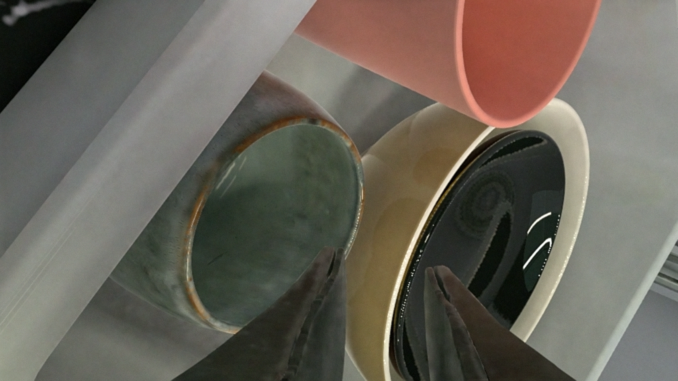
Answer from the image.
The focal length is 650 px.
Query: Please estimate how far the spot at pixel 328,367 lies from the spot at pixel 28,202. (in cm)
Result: 9.8 cm
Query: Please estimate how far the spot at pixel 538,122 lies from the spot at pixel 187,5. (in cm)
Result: 24.3 cm
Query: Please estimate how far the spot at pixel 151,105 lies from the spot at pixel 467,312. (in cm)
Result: 7.2 cm
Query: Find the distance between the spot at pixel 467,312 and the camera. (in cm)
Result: 11.2 cm
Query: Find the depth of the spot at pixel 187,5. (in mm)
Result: 185 mm
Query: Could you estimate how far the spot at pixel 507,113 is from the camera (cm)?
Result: 22.3 cm
